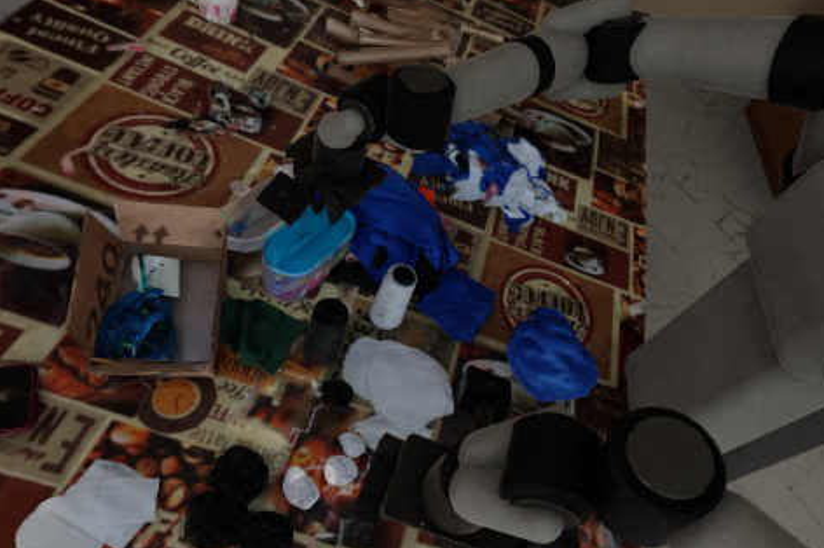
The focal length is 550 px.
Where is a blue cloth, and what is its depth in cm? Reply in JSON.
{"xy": [563, 374], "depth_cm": 81.3}
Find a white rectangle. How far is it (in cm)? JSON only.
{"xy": [67, 506], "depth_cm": 53.0}
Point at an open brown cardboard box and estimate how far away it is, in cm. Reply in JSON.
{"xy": [201, 232], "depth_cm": 67.6}
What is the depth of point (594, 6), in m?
0.618
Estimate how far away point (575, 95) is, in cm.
66.8
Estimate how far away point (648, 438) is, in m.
0.297
